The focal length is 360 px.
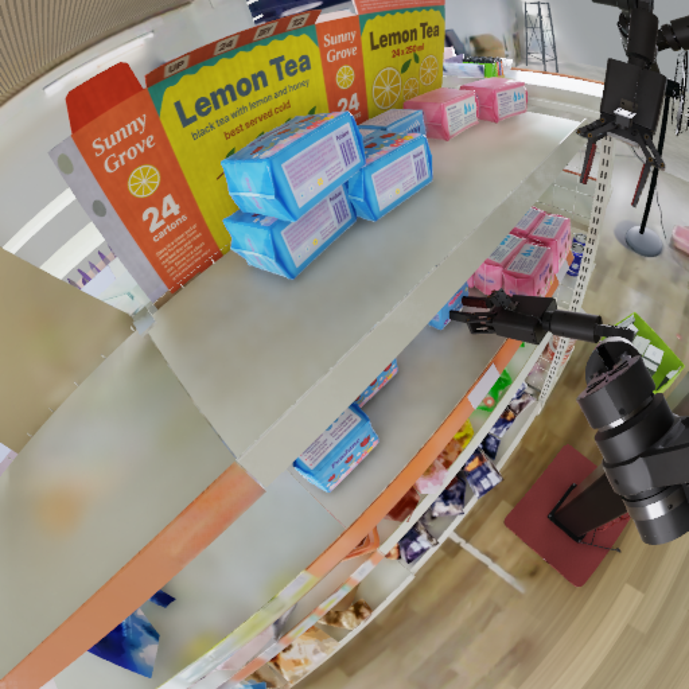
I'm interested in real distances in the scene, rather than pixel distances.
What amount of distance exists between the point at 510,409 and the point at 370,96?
1.264m

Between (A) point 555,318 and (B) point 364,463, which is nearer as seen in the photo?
(A) point 555,318

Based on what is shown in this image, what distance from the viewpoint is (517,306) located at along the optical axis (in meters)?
0.619

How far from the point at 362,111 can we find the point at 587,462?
1.573 meters

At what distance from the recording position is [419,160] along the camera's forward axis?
0.455 metres

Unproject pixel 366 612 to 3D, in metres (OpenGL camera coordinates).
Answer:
(0.080, -0.969, -1.041)

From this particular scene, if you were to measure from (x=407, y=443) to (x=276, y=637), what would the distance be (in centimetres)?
64.8

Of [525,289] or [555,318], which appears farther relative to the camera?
[525,289]

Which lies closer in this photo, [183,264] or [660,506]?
[660,506]

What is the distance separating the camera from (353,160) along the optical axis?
1.276 feet

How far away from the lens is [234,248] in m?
0.435

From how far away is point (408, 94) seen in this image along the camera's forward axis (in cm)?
60.1

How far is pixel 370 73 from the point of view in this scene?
1.651ft

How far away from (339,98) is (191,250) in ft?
1.140

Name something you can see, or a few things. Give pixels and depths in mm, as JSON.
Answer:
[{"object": "stacked blue pack", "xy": [280, 180], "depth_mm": 327}, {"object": "pink pad pack", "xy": [503, 104], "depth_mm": 594}, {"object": "dark blue snack bag", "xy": [483, 475], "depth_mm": 1232}, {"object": "white shelf structure", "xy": [606, 160], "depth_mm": 586}]

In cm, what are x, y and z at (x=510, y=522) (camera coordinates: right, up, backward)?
(67.7, -72.6, -122.8)

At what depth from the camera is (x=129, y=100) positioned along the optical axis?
0.283m

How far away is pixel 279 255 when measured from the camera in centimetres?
39.5
